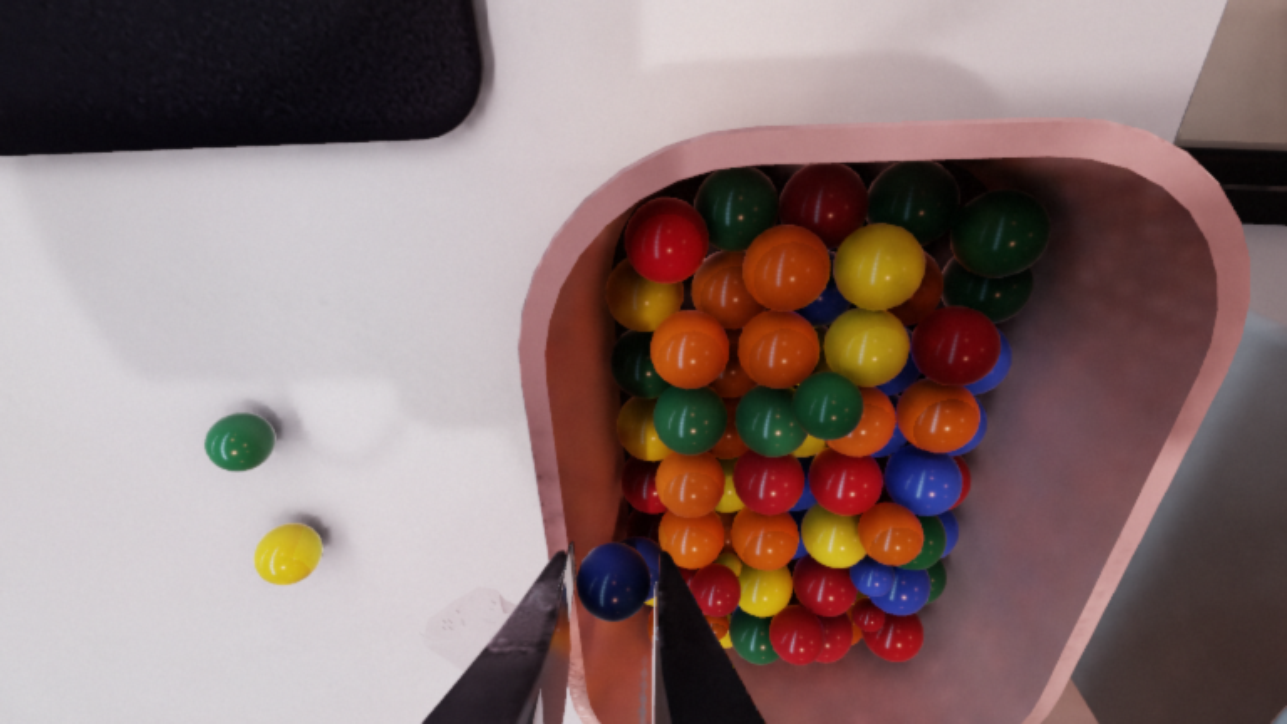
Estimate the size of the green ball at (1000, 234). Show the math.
Actual span ≈ 1.7 cm
Endpoints: (1000, 189), (1000, 277)
Span in pixels = 277 − 189 = 88 px
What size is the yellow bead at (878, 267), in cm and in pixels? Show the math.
Actual span ≈ 1.7 cm
Endpoints: (878, 223), (878, 310)
Span in pixels = 310 − 223 = 87 px
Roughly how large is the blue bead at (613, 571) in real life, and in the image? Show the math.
Actual span ≈ 1.2 cm
Endpoints: (613, 543), (613, 621)
Span in pixels = 621 − 543 = 78 px
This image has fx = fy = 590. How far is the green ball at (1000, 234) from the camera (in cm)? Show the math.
Depth = focal length × actual span ÷ span in pixels = 590 × 1.7 ÷ 88 = 11.4 cm
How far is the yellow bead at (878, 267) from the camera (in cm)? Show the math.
Depth = focal length × actual span ÷ span in pixels = 590 × 1.7 ÷ 87 = 11.5 cm
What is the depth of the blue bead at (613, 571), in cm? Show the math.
Depth = focal length × actual span ÷ span in pixels = 590 × 1.2 ÷ 78 = 9.1 cm
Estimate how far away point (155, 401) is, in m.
0.17
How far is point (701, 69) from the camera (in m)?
0.13
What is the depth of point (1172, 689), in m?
0.49
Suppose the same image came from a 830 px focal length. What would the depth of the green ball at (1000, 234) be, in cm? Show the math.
Depth = focal length × actual span ÷ span in pixels = 830 × 1.7 ÷ 88 = 16.0 cm
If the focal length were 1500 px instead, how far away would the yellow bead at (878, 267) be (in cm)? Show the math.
Depth = focal length × actual span ÷ span in pixels = 1500 × 1.7 ÷ 87 = 29.3 cm
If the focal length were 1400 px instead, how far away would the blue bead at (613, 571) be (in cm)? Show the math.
Depth = focal length × actual span ÷ span in pixels = 1400 × 1.2 ÷ 78 = 21.5 cm
